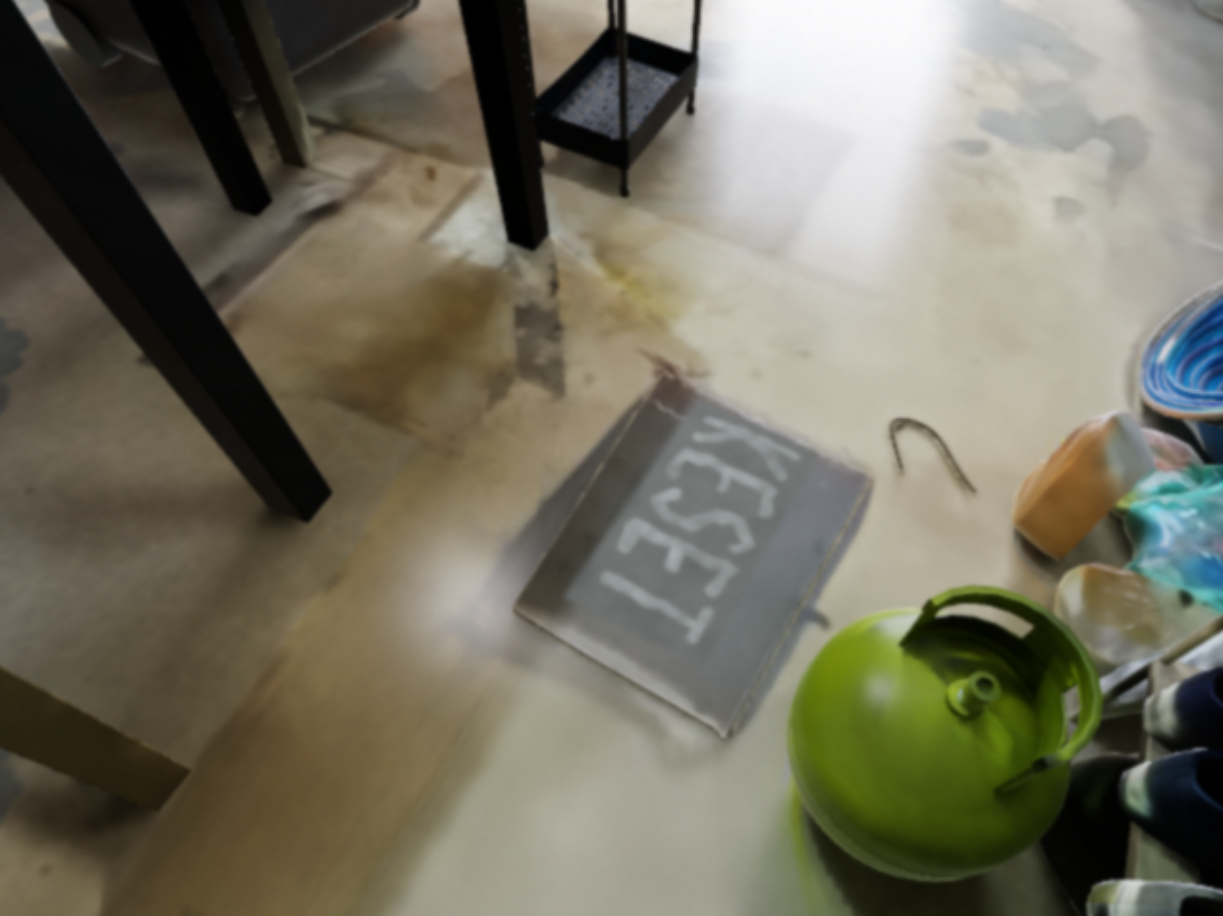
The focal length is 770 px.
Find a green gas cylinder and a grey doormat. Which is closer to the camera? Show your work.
Green gas cylinder: at (955, 774), depth ≈ 67.6 cm
Grey doormat: at (691, 479), depth ≈ 107.1 cm
Depths: 67.6 < 107.1
Closer: green gas cylinder
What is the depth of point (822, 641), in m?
0.976
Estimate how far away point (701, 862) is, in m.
0.830
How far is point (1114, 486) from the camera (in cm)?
91.5
